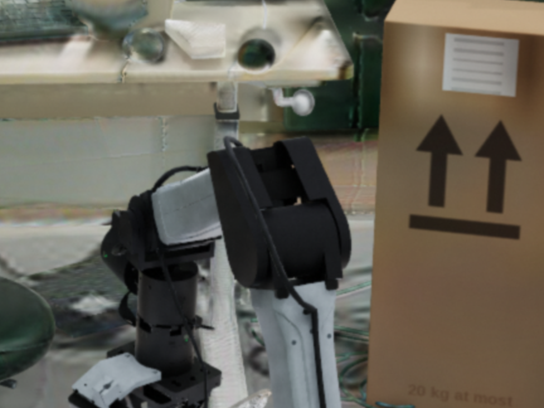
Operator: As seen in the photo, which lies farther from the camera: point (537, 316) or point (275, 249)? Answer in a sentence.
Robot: Point (537, 316) is further.
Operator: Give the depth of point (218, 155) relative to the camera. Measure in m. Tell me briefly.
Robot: 2.33 meters.
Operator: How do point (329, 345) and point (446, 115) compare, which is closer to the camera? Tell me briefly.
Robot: Point (329, 345), I think.
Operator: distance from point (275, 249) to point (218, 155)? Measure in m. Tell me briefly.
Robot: About 0.13 meters apart.
